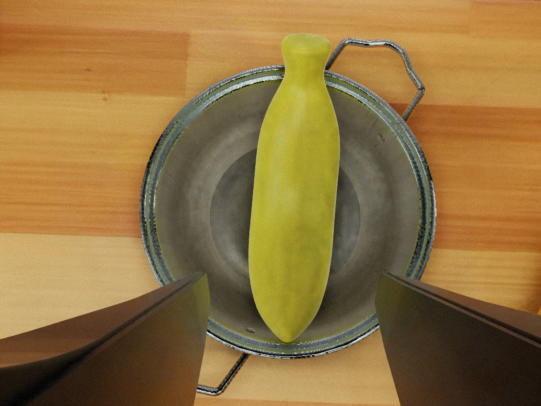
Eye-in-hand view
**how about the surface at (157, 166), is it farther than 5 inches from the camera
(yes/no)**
Yes

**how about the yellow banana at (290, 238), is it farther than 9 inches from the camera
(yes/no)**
No

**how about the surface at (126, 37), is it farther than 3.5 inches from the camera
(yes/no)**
Yes

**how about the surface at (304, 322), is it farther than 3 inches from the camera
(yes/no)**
Yes

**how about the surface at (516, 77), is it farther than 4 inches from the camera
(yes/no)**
Yes

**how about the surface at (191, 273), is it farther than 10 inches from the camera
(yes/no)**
No

